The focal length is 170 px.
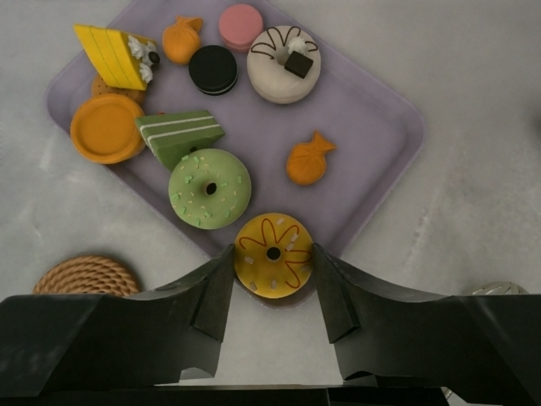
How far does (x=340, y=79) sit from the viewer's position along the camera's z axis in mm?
173

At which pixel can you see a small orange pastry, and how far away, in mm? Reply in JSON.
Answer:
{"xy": [301, 166], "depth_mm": 148}

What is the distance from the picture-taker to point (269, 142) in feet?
0.55

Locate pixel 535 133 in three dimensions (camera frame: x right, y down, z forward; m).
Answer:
(0.264, -0.069, 0.170)

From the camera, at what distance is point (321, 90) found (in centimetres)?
17.3

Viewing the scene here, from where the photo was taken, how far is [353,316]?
0.07m

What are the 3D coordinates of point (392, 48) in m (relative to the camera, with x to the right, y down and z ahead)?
(0.129, -0.163, 0.180)

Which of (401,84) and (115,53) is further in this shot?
(401,84)

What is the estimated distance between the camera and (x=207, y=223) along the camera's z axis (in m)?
0.14

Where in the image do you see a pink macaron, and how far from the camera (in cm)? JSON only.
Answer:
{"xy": [239, 17], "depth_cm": 16.9}

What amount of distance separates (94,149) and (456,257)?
1.107ft

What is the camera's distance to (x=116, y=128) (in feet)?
0.48

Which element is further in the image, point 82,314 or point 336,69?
point 336,69

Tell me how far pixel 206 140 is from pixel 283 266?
5.07 inches

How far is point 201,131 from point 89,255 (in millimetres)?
149

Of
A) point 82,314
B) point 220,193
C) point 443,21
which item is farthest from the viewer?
point 443,21

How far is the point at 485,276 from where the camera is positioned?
156 mm

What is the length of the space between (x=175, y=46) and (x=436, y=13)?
0.906 ft

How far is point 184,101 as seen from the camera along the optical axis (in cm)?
17.2

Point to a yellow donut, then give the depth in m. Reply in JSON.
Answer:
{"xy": [268, 283], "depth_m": 0.128}

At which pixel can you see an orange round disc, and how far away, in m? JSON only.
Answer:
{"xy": [93, 130], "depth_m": 0.148}

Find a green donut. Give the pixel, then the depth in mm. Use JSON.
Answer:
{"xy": [194, 189], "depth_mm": 138}
